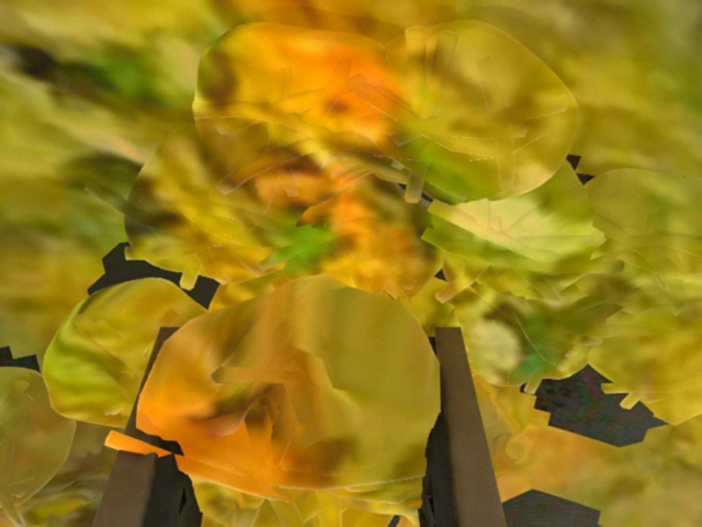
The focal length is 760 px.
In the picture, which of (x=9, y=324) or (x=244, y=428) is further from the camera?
(x=9, y=324)

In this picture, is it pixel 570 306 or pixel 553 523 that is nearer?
pixel 570 306

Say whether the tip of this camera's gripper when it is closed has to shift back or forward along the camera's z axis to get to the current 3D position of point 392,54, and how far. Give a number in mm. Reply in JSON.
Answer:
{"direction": "forward", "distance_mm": 20}

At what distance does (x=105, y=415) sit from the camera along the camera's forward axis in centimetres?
22.1

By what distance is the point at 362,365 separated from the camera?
9.6cm

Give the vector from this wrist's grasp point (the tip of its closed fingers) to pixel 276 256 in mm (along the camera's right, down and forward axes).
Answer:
(-12, -21, 66)

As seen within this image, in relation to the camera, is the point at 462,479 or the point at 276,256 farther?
the point at 276,256

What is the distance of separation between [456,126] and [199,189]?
0.06m

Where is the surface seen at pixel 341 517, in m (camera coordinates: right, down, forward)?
(-0.001, 0.040, 0.118)

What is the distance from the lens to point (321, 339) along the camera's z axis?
0.10m

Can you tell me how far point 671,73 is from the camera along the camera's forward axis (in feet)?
0.48

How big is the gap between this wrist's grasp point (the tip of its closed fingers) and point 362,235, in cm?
6.7

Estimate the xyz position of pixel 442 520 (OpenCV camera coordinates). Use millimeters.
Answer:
(11, 32, 93)

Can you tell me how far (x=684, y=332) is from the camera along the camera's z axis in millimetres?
196

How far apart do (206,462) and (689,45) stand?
0.365 feet

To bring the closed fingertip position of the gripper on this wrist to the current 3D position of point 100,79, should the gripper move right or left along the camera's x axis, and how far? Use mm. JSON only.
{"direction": "left", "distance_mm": 45}

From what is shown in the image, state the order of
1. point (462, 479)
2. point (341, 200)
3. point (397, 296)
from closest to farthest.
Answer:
point (462, 479)
point (341, 200)
point (397, 296)

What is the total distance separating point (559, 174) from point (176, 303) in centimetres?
10.8

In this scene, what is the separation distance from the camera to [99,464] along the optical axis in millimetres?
250

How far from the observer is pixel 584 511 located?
26.0cm

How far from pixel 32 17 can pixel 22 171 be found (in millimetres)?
45

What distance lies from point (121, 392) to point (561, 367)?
0.12m

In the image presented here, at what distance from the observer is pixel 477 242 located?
0.18 meters

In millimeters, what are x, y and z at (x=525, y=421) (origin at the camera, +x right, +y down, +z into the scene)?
(57, 52, 249)

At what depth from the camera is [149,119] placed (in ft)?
0.56

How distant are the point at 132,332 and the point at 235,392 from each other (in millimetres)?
115

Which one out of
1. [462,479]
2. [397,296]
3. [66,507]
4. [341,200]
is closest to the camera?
[462,479]
